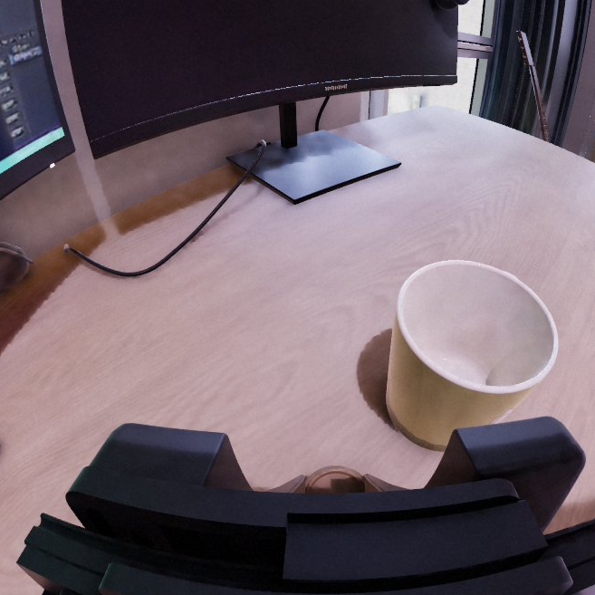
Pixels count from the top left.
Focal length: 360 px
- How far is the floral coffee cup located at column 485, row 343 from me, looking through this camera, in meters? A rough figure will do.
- 0.19 m.
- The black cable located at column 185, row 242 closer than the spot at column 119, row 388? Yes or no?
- No.
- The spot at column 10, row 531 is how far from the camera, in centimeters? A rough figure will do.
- 14 cm.
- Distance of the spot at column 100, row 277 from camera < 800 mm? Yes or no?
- Yes.
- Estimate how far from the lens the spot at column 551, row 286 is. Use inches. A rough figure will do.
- 11 in.
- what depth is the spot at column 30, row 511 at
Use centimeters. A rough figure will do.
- 15 cm.
